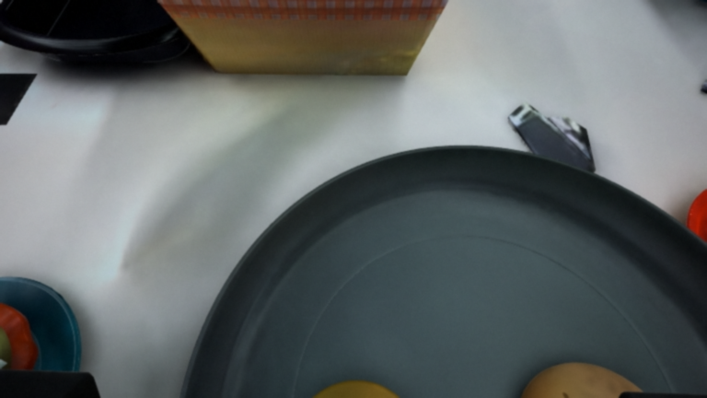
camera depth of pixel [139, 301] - 21.0 cm
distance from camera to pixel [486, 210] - 22.8 cm
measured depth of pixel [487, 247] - 21.7 cm
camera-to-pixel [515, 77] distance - 29.4 cm
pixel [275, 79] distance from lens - 29.4 cm
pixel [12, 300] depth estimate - 20.3 cm
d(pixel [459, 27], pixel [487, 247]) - 19.8 cm
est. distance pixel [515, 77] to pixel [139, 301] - 28.5 cm
